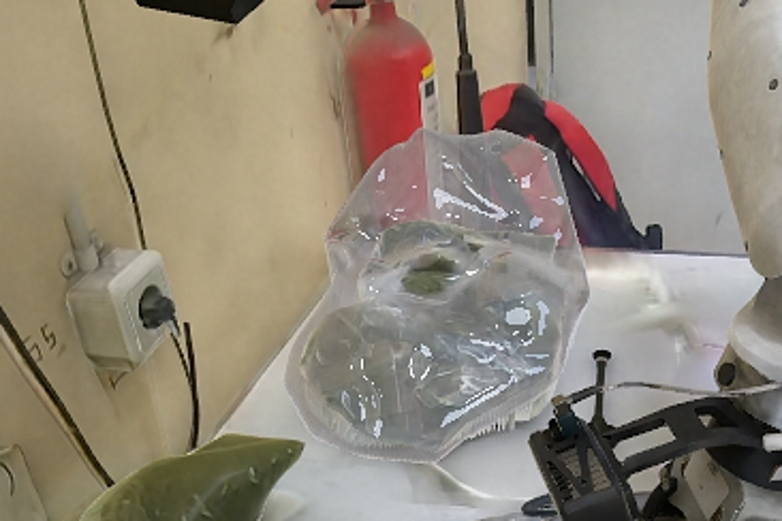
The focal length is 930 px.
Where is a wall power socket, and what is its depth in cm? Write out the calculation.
Location: (144, 310)
Endpoints: (105, 258), (144, 360)
Span in the image = sqrt((144 - 105)^2 + (360 - 258)^2) = 109 px
Actual span ≈ 9.4 cm
Distance from the camera = focal length * actual span / span in the image = 930 * 9.4 / 109 = 80.2 cm
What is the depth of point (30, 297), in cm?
72.2
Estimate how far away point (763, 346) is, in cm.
46.4
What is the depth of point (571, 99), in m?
2.253
